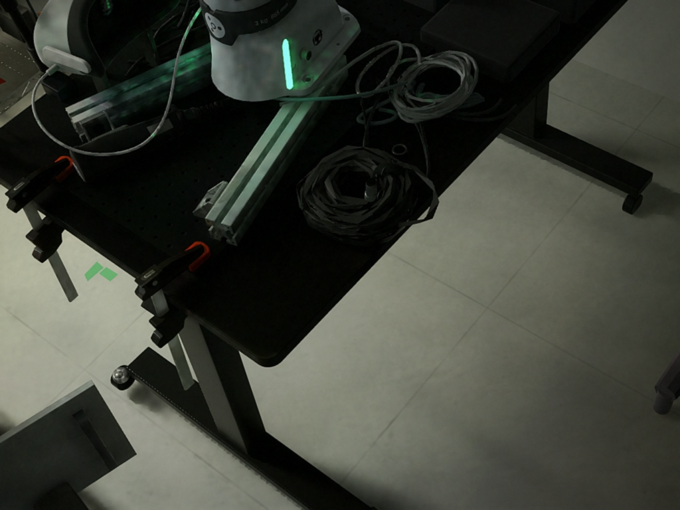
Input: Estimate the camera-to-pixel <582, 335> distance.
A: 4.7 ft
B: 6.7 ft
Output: B
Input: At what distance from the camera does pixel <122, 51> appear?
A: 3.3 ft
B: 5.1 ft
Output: B
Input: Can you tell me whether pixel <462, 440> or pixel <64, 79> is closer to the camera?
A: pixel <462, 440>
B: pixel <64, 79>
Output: B
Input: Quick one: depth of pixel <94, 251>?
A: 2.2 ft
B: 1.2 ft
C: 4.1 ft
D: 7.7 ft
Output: D
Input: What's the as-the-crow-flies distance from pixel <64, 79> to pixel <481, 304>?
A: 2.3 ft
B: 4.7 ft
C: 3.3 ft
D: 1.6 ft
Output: C
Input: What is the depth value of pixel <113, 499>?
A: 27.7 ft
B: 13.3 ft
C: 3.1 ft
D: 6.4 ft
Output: D
